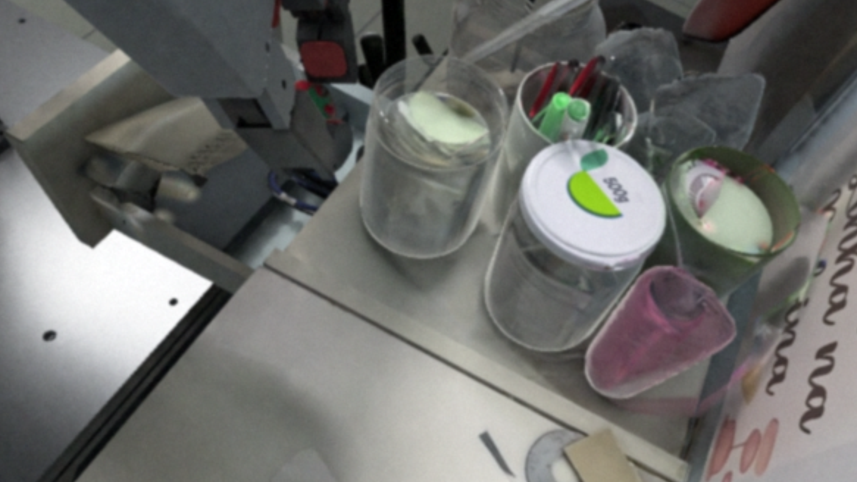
<question>Tell me how wide the white jar lid @ 562,187 is.
1) 1.1 in 2) 1.8 in 3) 3.2 in</question>
<answer>3</answer>
<question>Tell me the distance from the viewpoint to the clear jar @ 399,190.
1) 15.0 in 2) 27.0 in</question>
<answer>1</answer>
<question>How much distance separates the camera from the white jar lid @ 562,187?
1) 37.8 in 2) 63.1 in 3) 22.7 in 4) 13.6 in</question>
<answer>4</answer>
